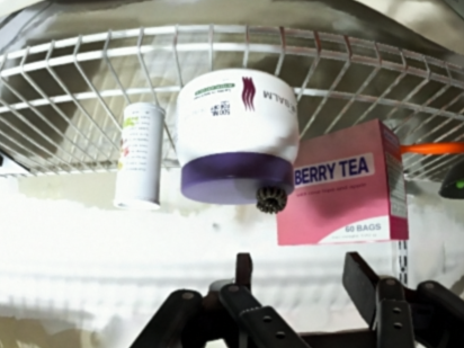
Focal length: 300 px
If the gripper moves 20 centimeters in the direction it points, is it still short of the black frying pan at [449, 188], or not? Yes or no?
yes
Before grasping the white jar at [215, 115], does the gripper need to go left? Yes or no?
yes
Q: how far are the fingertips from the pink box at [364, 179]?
15.6 centimeters
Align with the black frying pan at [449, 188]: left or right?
right
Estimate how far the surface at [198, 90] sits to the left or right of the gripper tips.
left: 6.3 centimeters
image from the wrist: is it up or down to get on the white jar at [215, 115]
up
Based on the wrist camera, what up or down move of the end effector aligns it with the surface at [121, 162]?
up: 5.2 centimeters
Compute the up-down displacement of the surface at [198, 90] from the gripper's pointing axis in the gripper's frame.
up: 10.6 centimeters
